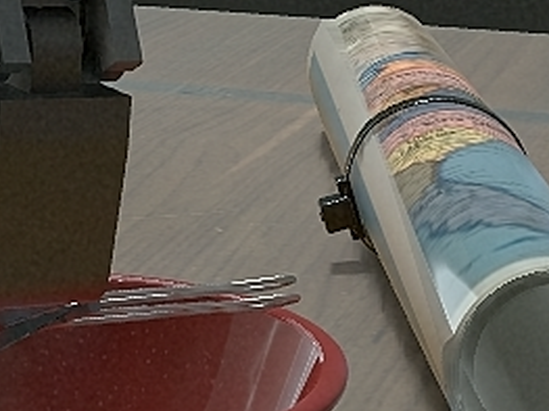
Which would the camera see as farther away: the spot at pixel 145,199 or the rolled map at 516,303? That would be the spot at pixel 145,199.
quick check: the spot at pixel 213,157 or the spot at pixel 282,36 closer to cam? The spot at pixel 213,157 is closest.
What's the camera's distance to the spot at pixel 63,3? Close to 543 millimeters.
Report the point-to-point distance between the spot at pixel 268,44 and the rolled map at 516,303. About 525 millimeters apart.
